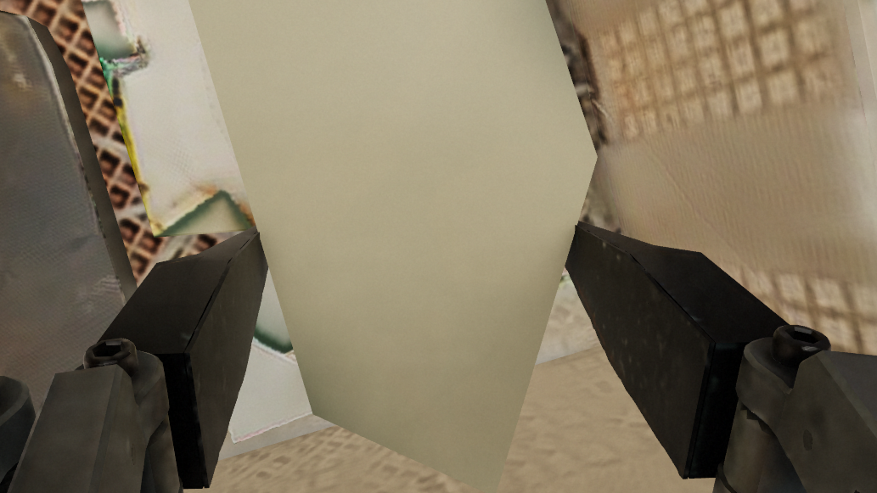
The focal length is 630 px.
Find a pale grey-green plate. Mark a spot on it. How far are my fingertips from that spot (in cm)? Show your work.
Where the fingertips would meet: pixel (413, 230), depth ≈ 13.5 cm
Pale grey-green plate: pixel (418, 246), depth ≈ 12.2 cm
Ahead = object depth − fingertip depth = 12.2 − 13.5 = -1.3 cm
Right of the fingertips ≈ 0.0 cm
Down from the fingertips ≈ 0.3 cm
Total distance = √(ahead² + right² + down²) = √((-1.3)² + 0.0² + 0.3²) = 1.3 cm
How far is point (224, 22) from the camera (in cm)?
11.3
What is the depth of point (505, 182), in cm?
12.0
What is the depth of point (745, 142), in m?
0.250
